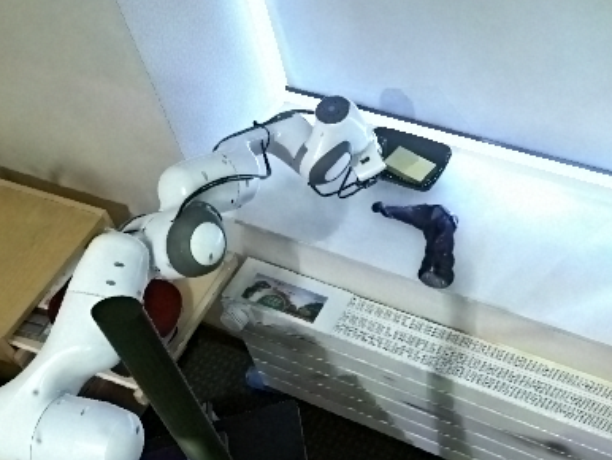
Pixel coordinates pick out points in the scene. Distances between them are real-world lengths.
<question>For the log: distance between point column 295, row 235 and point column 351, row 40?</question>
<answer>1.6 feet</answer>
<question>What's the as-the-crow-flies distance from point column 409, row 364 to point column 225, row 126?</question>
<answer>2.3 feet</answer>
<question>point column 328, row 370 further than 10 feet from cam
Write 1 for yes and 0 for no.</question>
<answer>0</answer>
<question>depth of point column 313, row 257</question>
<answer>6.4 feet</answer>
<question>i need the depth for point column 351, row 40</question>
<answer>6.2 feet</answer>
